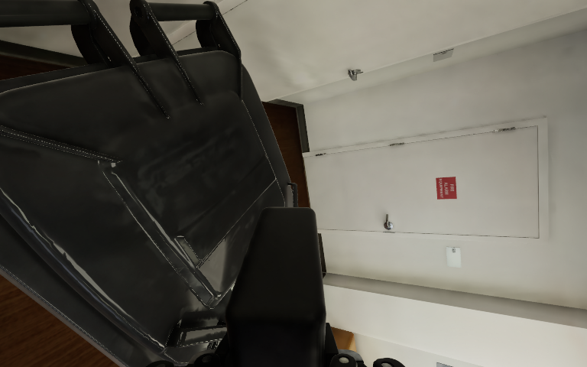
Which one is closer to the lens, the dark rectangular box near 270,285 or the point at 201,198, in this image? the dark rectangular box near 270,285
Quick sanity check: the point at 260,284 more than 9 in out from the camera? no
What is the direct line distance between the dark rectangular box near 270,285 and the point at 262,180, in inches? 13.7 in
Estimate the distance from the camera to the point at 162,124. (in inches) 12.2 in
